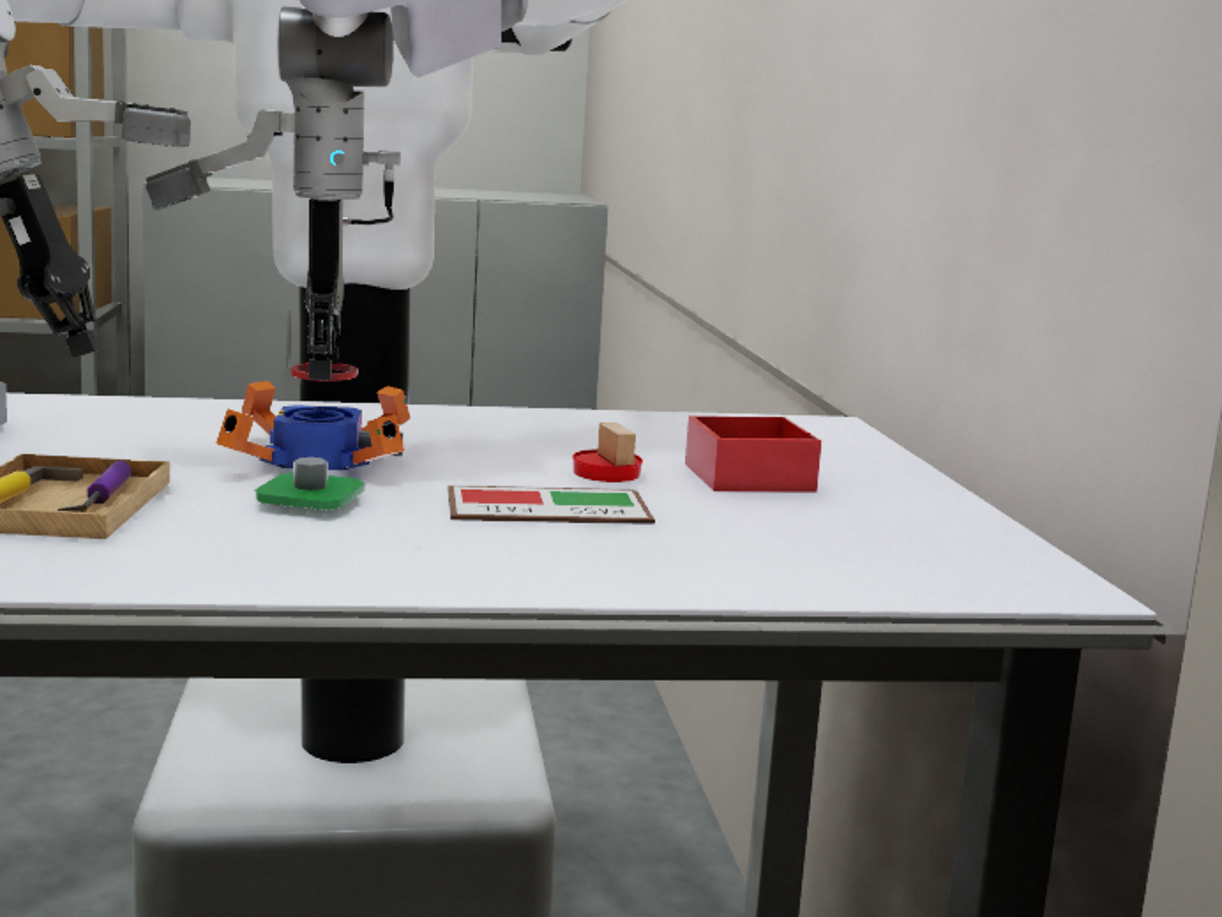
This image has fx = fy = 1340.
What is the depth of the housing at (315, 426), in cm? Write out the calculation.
True span ≈ 14.3 cm
Endpoints: (222, 422), (398, 430)
Apparent span = √((398 - 222)² + (430 - 422)²) = 176 px
Depth = focal length · true span / apparent span = 1340 · 14.3 / 176 = 108.9 cm
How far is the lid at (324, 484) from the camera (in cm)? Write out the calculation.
True span ≈ 7.2 cm
Endpoints: (273, 478), (365, 489)
Apparent span = √((365 - 273)² + (489 - 478)²) = 93 px
Depth = focal length · true span / apparent span = 1340 · 7.2 / 93 = 103.7 cm
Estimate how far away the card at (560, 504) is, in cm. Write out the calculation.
True span ≈ 15.6 cm
Endpoints: (448, 502), (645, 506)
Apparent span = √((645 - 448)² + (506 - 502)²) = 197 px
Depth = focal length · true span / apparent span = 1340 · 15.6 / 197 = 106.1 cm
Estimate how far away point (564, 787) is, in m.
2.15
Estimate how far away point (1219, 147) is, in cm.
85.0
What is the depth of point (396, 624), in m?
0.82
